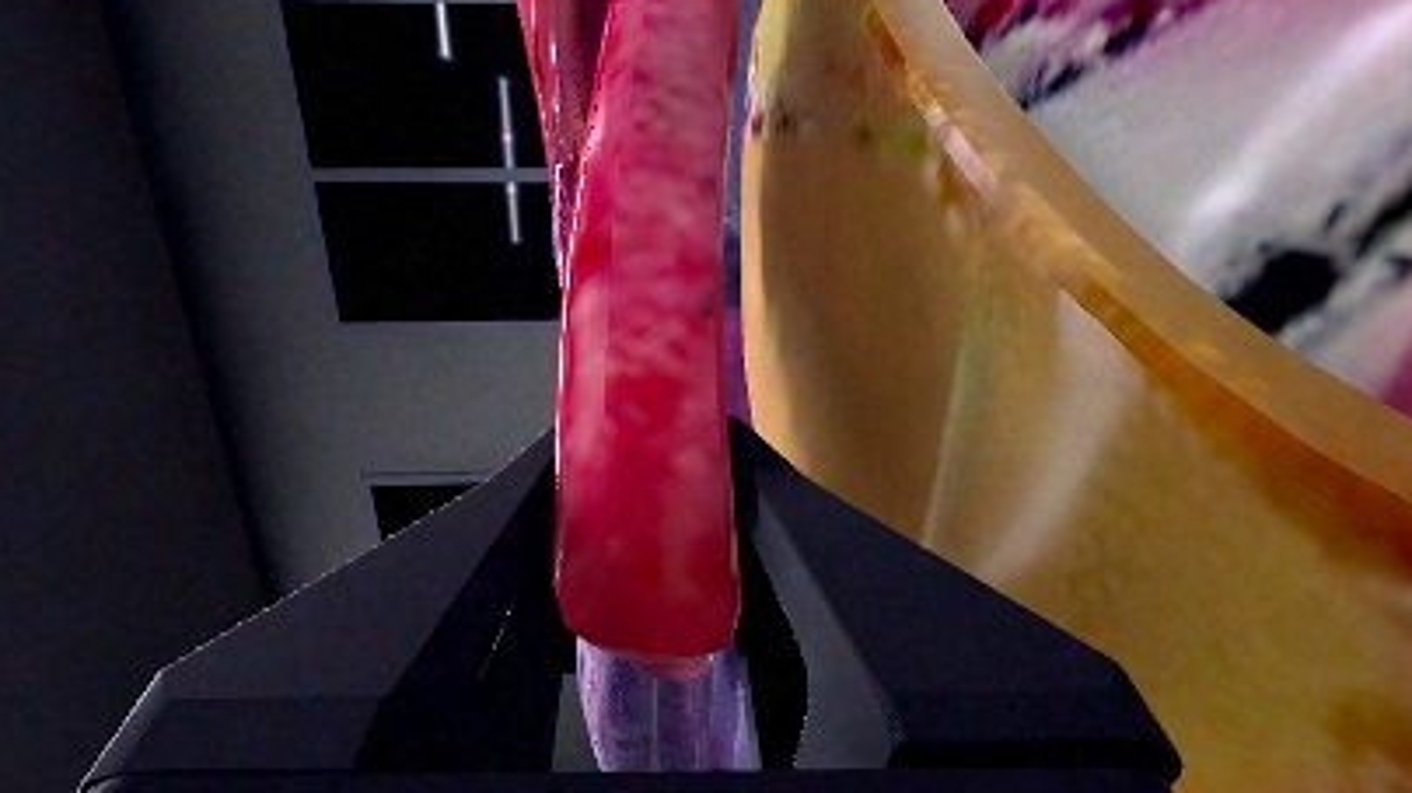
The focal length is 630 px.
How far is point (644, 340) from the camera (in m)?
0.09
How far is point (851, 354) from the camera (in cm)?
17.0
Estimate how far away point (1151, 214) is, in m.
0.12
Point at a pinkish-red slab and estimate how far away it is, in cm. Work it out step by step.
Location: (630, 232)
Edges: (570, 216), (723, 216)
Size in pixels = 723 - 570 = 153 px
Actual size ≈ 2.4 cm
Distance = focal length * actual size / size in pixels = 630 * 2.4 / 153 = 9.9 cm
